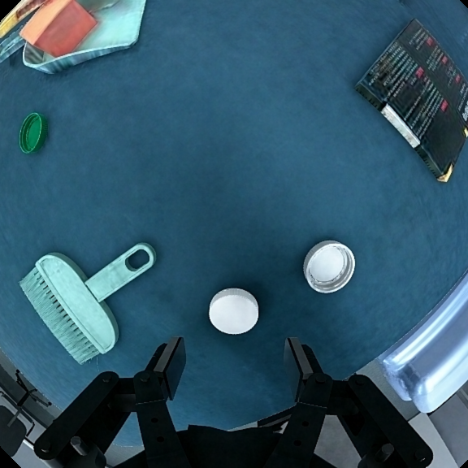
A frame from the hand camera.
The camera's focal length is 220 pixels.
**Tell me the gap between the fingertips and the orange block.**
28.4 cm

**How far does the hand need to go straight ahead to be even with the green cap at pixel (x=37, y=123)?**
2.2 cm

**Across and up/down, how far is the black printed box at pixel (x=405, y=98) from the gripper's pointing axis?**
Right: 13.3 cm, up: 18.0 cm

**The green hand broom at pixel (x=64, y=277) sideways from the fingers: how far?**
Left: 16.1 cm

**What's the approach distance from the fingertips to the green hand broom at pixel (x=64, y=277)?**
3.7 cm

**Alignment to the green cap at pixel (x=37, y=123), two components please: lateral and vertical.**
Left: 18.8 cm, up: 17.6 cm

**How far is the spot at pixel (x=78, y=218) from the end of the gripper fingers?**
16.2 cm

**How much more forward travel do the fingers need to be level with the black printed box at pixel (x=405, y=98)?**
1.2 cm

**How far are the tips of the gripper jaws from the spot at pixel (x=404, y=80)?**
24.0 cm

